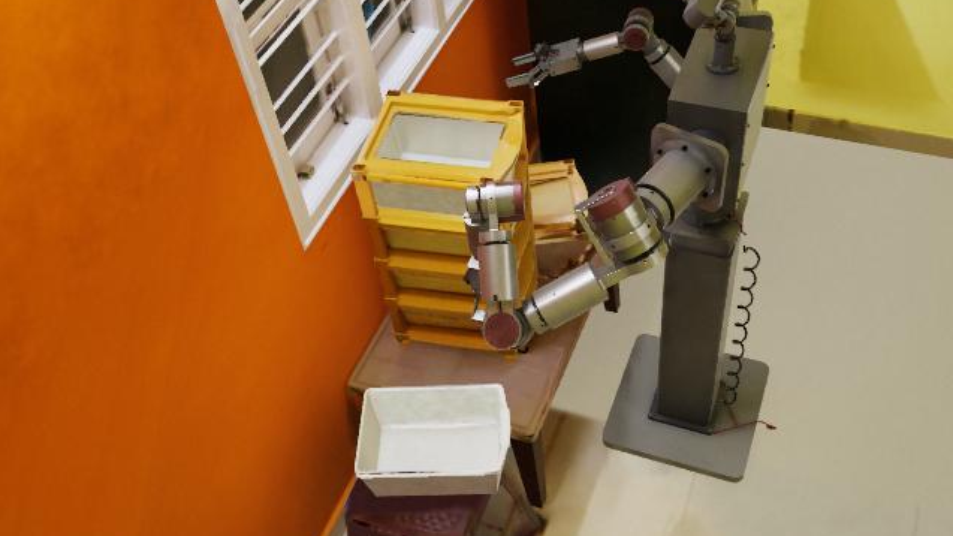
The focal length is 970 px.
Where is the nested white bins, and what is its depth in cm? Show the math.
Location: (445, 416)
Edge pixels: (359, 432), (509, 426)
Size in the image = √((509 − 359)² + (432 − 426)²) = 150 px
Physical size ≈ 35.9 cm
Depth = focal length × physical size ÷ size in the image = 970 × 35.9 ÷ 150 = 232.2 cm
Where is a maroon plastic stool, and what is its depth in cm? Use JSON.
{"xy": [445, 530], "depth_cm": 224.7}
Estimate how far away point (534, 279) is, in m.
2.733
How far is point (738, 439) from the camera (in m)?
2.818
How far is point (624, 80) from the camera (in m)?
2.924
